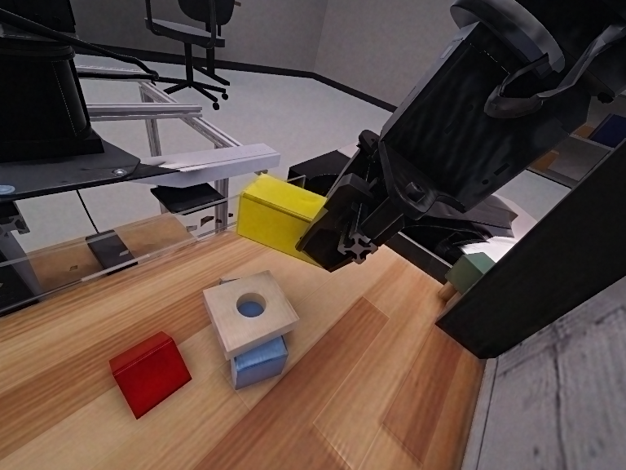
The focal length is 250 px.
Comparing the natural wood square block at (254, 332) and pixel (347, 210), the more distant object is the natural wood square block at (254, 332).
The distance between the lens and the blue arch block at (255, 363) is 5 in.
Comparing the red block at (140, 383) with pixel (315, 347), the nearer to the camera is the red block at (140, 383).
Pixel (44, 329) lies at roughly 6 in from the camera.
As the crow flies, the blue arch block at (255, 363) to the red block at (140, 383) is 2 in.
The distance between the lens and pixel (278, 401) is 6 in.
